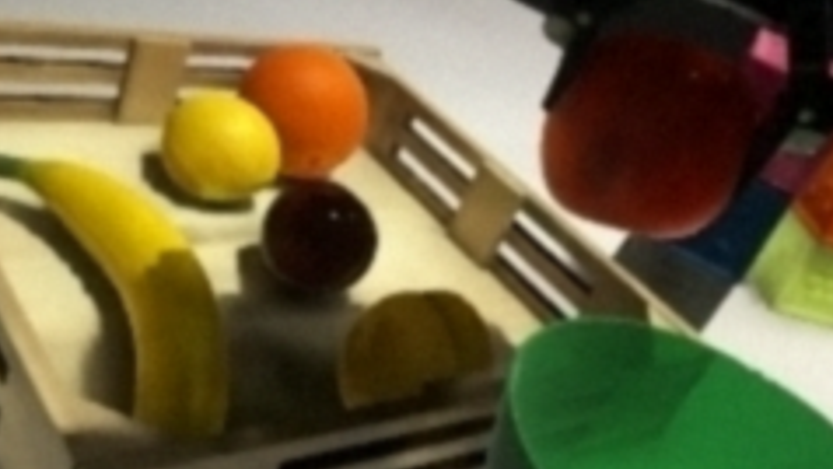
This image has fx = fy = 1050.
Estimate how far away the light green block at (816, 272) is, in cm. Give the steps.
Physical size ≈ 5.1 cm
Edges: (791, 317), (832, 245)
Apparent size = sqrt((832 - 791)^2 + (317 - 245)^2) = 83 px
Distance = focal length * physical size / apparent size = 1050 * 5.1 / 83 = 64.5 cm
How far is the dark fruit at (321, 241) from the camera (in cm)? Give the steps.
Physical size ≈ 5.2 cm
Edges: (277, 196), (359, 279)
Apparent size = sqrt((359 - 277)^2 + (279 - 196)^2) = 117 px
Distance = focal length * physical size / apparent size = 1050 * 5.2 / 117 = 46.7 cm
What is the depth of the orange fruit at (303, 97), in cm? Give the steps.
Physical size ≈ 6.8 cm
Edges: (275, 49), (341, 163)
Apparent size = sqrt((341 - 275)^2 + (163 - 49)^2) = 132 px
Distance = focal length * physical size / apparent size = 1050 * 6.8 / 132 = 54.1 cm
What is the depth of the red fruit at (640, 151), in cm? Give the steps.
Physical size ≈ 7.0 cm
Edges: (616, 227), (678, 38)
Apparent size = sqrt((678 - 616)^2 + (227 - 38)^2) = 199 px
Distance = focal length * physical size / apparent size = 1050 * 7.0 / 199 = 36.9 cm
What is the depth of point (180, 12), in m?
0.722
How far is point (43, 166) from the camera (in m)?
0.443
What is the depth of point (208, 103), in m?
0.499
